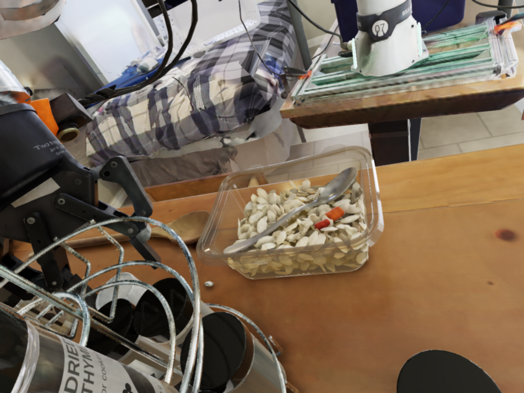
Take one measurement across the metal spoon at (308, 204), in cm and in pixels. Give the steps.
True size ~ 15.5 cm
Edges: (238, 251), (357, 173)
Size in pixels = sqrt((357 - 238)**2 + (251 - 173)**2) = 142 px
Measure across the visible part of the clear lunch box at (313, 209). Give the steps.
True size ~ 18.1 cm
Edges: (207, 218), (381, 204)
Size in pixels = sqrt((381 - 207)**2 + (218 - 204)**2) = 175 px
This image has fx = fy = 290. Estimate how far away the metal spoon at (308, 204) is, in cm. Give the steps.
Distance = focal length * true size / size in pixels = 290 * 15.5 / 142 = 31.7 cm
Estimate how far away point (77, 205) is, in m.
0.239
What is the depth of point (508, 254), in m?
0.253
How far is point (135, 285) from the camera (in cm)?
26.6
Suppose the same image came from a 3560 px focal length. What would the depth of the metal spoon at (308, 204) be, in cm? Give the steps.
Distance = focal length * true size / size in pixels = 3560 * 15.5 / 142 = 388.6 cm
